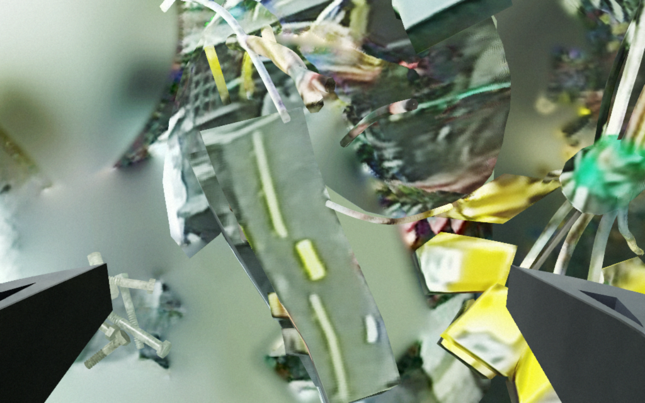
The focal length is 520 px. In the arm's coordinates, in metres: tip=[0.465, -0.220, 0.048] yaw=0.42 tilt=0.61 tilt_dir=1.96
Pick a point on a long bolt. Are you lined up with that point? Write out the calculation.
Long bolt: pixel (126, 325)
Spot straight below the gripper: (309, 335)
Offset right in the image ~ -0.109 m
Offset up in the image ~ 0.010 m
Image right, in the arm's axes = (cos(yaw), sin(yaw)) = (cos(0.42), sin(0.42)) = (0.913, 0.408)
Image up, in the arm's axes = (-sin(yaw), cos(yaw)) = (-0.408, 0.913)
Move = offset right * image right + offset up * image up = -0.109 * (0.913, 0.408) + 0.010 * (-0.408, 0.913) = (-0.104, -0.035) m
Target = tip + move = (0.465, -0.220) + (-0.104, -0.035) = (0.361, -0.255) m
Distance to move = sqrt((-0.104)**2 + (-0.035)**2) = 0.110 m
Lined up (within 0.02 m)? 0.110 >= 0.02, so no
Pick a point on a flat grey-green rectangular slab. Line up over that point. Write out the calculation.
Flat grey-green rectangular slab: pixel (319, 288)
Spot straight below the gripper: (309, 335)
Offset right in the image ~ 0.004 m
Offset up in the image ~ 0.020 m
Image right, in the arm's axes = (cos(yaw), sin(yaw)) = (cos(0.42), sin(0.42)) = (0.913, 0.408)
Image up, in the arm's axes = (-sin(yaw), cos(yaw)) = (-0.408, 0.913)
Move = offset right * image right + offset up * image up = 0.004 * (0.913, 0.408) + 0.020 * (-0.408, 0.913) = (-0.005, 0.020) m
Target = tip + move = (0.465, -0.220) + (-0.005, 0.020) = (0.460, -0.200) m
Distance to move = sqrt((-0.005)**2 + 0.020**2) = 0.021 m
Lined up before the move (within 0.02 m)? 0.021 >= 0.02, so no
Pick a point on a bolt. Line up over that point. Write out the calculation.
Bolt: pixel (116, 280)
Spot straight below the gripper: (309, 335)
Offset right in the image ~ -0.117 m
Offset up in the image ~ 0.037 m
Image right, in the arm's axes = (cos(yaw), sin(yaw)) = (cos(0.42), sin(0.42)) = (0.913, 0.408)
Image up, in the arm's axes = (-sin(yaw), cos(yaw)) = (-0.408, 0.913)
Move = offset right * image right + offset up * image up = -0.117 * (0.913, 0.408) + 0.037 * (-0.408, 0.913) = (-0.122, -0.014) m
Target = tip + move = (0.465, -0.220) + (-0.122, -0.014) = (0.343, -0.234) m
Distance to move = sqrt((-0.122)**2 + (-0.014)**2) = 0.123 m
Lined up before the move (within 0.02 m)? 0.123 >= 0.02, so no
